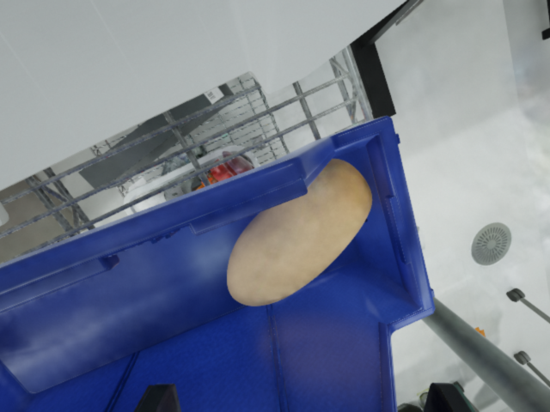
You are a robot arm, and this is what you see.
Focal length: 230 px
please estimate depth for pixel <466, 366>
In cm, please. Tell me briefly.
The depth of pixel <466, 366> is 123.3 cm.
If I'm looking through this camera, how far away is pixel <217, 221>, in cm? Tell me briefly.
Measured from the camera, pixel <217, 221> is 6.7 cm away.
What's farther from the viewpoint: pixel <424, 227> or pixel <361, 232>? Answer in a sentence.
Between pixel <424, 227> and pixel <361, 232>, the object deeper in the scene is pixel <424, 227>.
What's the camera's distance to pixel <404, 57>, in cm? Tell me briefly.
The scene depth at pixel <404, 57> is 85.7 cm.
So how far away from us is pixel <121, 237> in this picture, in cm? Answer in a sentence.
From the look of it, pixel <121, 237> is 6.6 cm from the camera.
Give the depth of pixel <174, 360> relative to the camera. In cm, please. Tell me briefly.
The range from the camera to pixel <174, 360> is 19.7 cm.
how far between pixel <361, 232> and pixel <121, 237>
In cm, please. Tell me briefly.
Between pixel <361, 232> and pixel <121, 237>, the distance is 17.9 cm.
